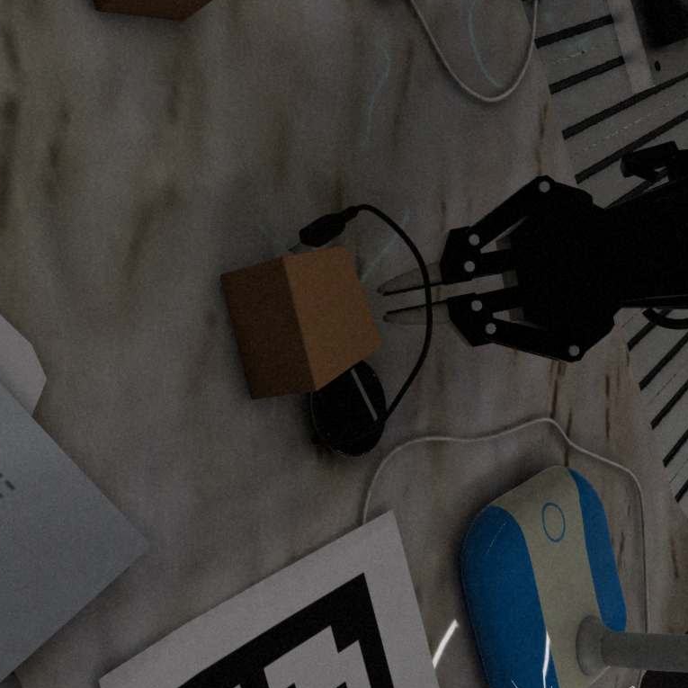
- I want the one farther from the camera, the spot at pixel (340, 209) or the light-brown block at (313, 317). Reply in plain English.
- That's the spot at pixel (340, 209).
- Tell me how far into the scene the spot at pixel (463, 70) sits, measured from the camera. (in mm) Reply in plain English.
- Roughly 697 mm.
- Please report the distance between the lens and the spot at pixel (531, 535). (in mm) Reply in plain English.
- It's roughly 619 mm from the lens.
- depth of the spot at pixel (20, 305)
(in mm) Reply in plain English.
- It's about 414 mm away.
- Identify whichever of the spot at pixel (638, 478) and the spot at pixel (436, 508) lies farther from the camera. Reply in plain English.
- The spot at pixel (638, 478) is the farther one.
